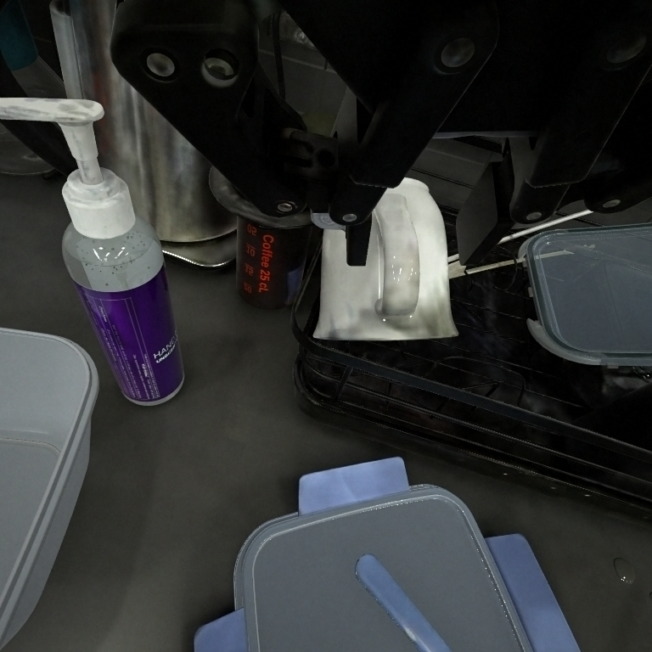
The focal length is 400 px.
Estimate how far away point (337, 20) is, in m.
0.062
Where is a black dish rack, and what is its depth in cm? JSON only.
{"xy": [304, 339], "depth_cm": 21.9}
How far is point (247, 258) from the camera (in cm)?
34.0
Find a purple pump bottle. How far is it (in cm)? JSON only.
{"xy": [106, 221], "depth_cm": 18.3}
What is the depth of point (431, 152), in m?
0.444
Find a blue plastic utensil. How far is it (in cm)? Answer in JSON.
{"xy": [416, 630], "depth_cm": 23.5}
